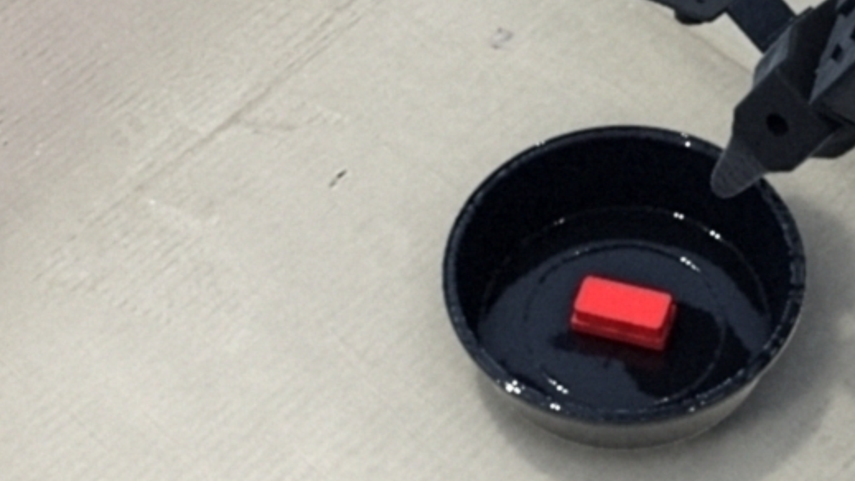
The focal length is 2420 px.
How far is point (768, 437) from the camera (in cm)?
95.8
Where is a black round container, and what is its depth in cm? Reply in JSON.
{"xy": [495, 285], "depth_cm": 101.2}
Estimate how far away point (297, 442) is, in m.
0.98
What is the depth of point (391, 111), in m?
1.07
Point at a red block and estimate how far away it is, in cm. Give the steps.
Position in the image: (640, 323)
Endpoints: (575, 301), (671, 324)
Size in pixels = √((671 - 575)² + (324 - 301)²) = 99 px
Physical size ≈ 4.0 cm
Depth = focal length × physical size / size in pixels = 2420 × 4.0 / 99 = 97.8 cm
